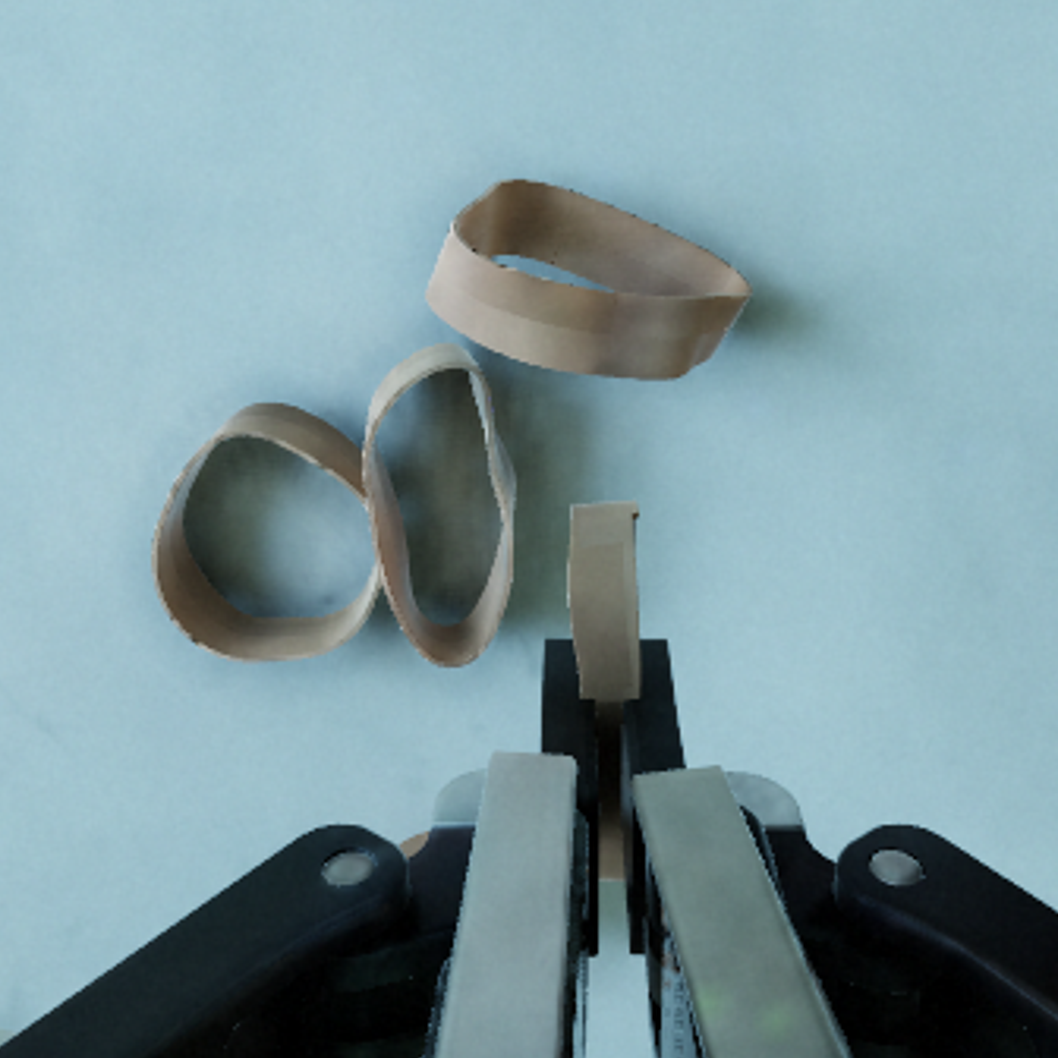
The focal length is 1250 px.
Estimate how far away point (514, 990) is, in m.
0.100
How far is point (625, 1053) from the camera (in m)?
0.263
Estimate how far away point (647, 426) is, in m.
0.215
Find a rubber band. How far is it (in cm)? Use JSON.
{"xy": [388, 530], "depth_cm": 21.0}
